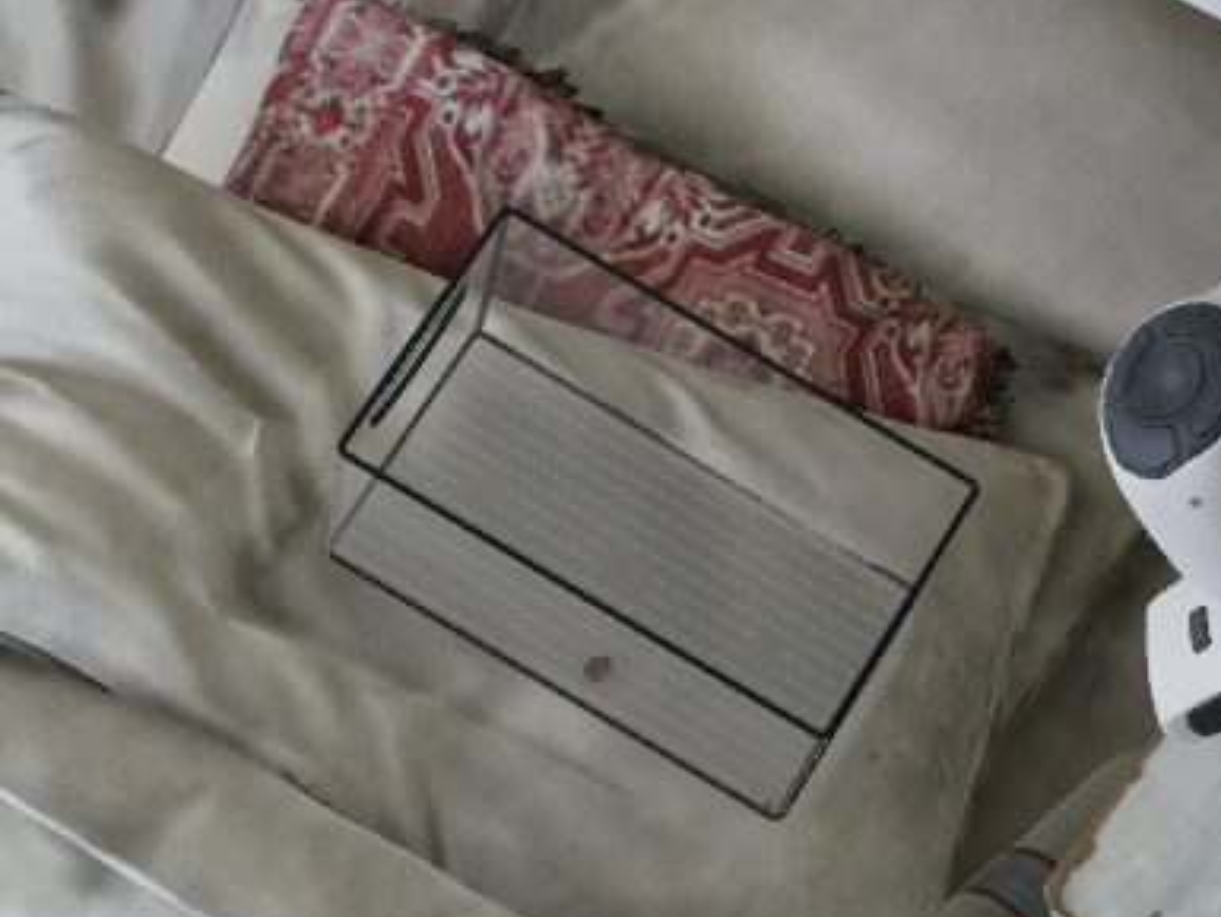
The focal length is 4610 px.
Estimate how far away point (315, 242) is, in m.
2.224
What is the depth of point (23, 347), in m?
2.130
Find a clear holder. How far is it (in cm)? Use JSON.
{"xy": [455, 502], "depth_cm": 216.6}
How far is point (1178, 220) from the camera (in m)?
2.364
